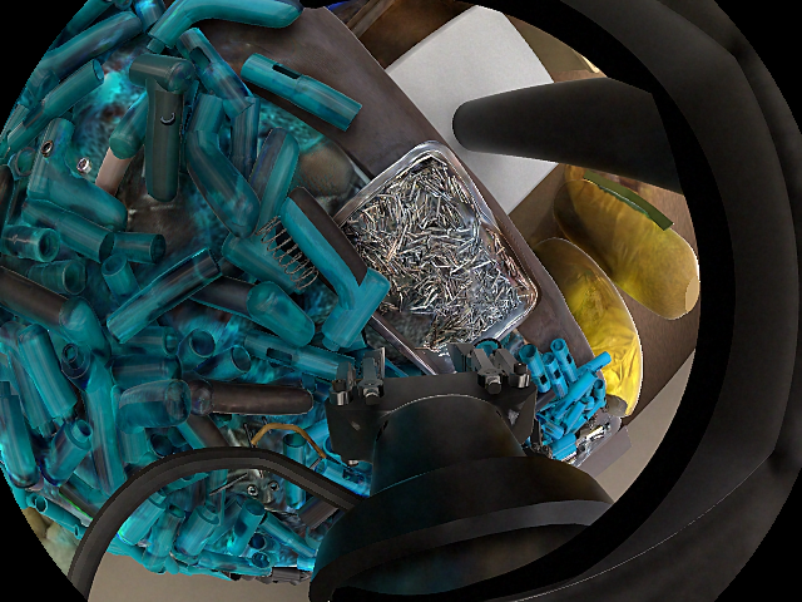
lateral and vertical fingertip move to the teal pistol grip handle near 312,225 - Left: 8.3 cm / up: 9.9 cm.
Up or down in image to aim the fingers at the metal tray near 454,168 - Up.
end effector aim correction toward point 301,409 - Left: 10.6 cm / down: 6.7 cm.
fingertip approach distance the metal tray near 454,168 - 5.1 cm.
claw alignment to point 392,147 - Left: 1.9 cm / up: 18.5 cm.
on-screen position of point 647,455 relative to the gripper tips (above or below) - Below.
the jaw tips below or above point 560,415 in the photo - Above.
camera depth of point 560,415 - 50.4 cm.
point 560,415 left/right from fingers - Right: 31.0 cm.
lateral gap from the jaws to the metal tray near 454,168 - Right: 4.1 cm.
